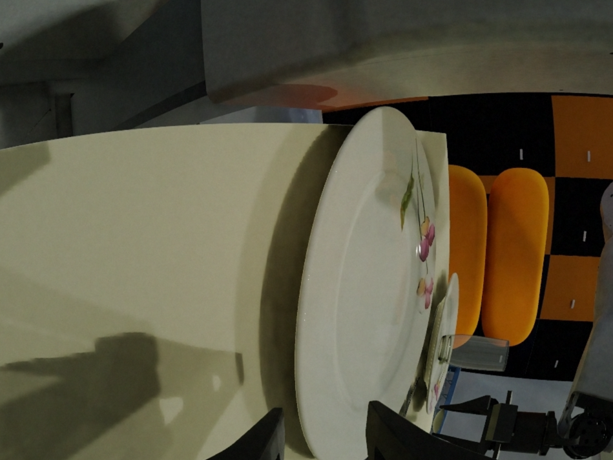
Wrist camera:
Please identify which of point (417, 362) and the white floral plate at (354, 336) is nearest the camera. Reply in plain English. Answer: Depth-wise, of point (417, 362) and the white floral plate at (354, 336), the nearer is the white floral plate at (354, 336).
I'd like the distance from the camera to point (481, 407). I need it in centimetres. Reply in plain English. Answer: From where the picture was taken, point (481, 407) is about 31.7 cm away.
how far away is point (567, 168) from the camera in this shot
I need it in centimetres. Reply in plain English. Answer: Point (567, 168) appears at a camera distance of 99.8 cm.
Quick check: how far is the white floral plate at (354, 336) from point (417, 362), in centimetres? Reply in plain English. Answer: From the white floral plate at (354, 336) to point (417, 362) it is 16.4 cm.
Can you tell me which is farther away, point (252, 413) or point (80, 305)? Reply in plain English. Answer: Of the pair point (252, 413) and point (80, 305), the one farther out is point (252, 413).
